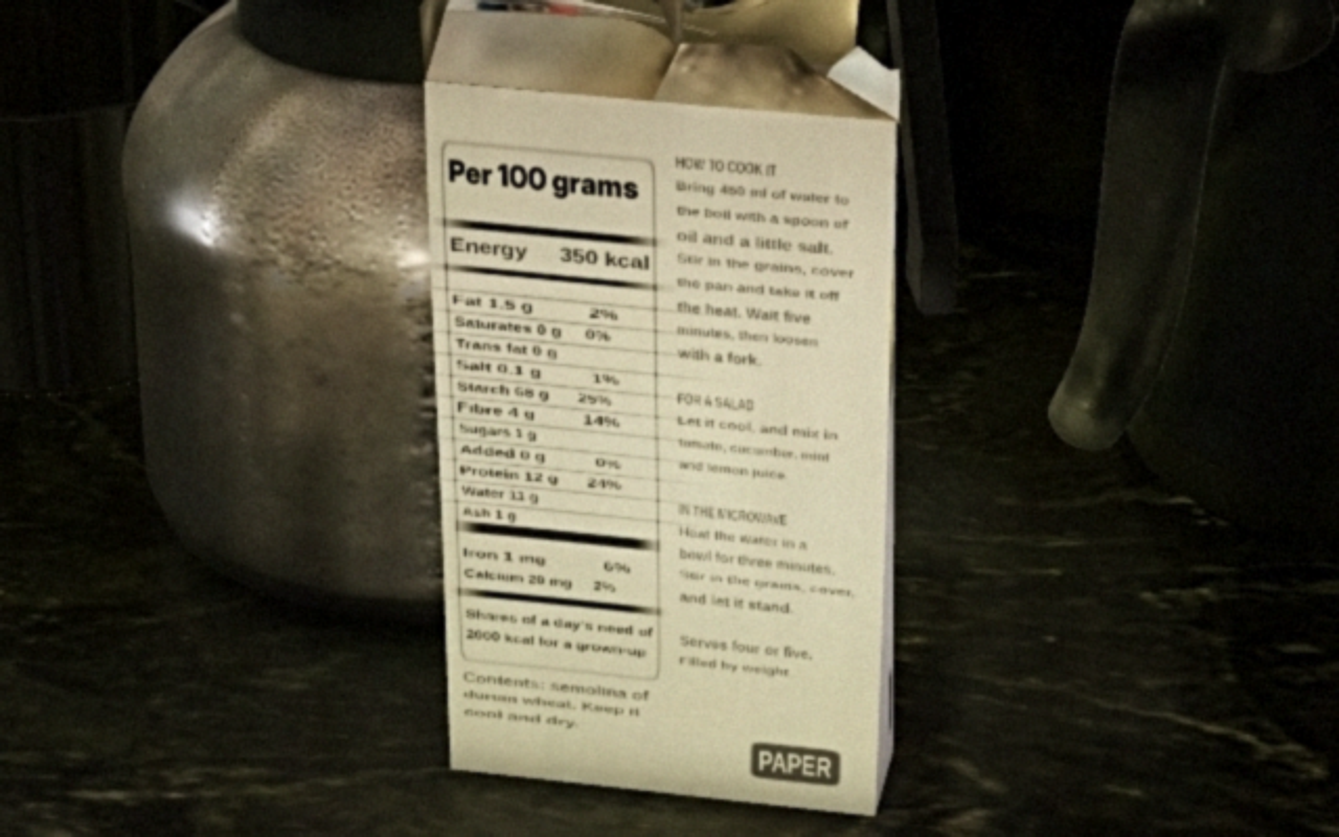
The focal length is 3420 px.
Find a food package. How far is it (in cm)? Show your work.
Pixel: (704, 187)
Endpoints: (437, 408), (893, 408)
Apparent size = 893 - 437 = 456 px
Real size ≈ 9.7 cm
Depth = focal length * real size / apparent size = 3420 * 9.7 / 456 = 72.8 cm
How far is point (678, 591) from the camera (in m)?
0.728
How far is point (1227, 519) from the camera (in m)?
0.863
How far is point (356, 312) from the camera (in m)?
0.779
